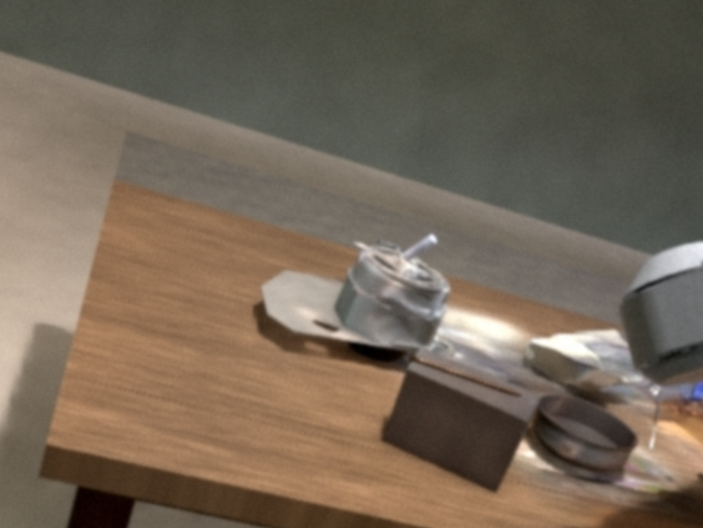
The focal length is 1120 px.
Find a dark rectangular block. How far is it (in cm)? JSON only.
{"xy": [434, 400], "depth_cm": 120.0}
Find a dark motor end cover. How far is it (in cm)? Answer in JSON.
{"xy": [560, 431], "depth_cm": 130.9}
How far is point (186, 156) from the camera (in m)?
2.15
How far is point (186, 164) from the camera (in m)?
2.10
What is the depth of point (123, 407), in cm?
110.0
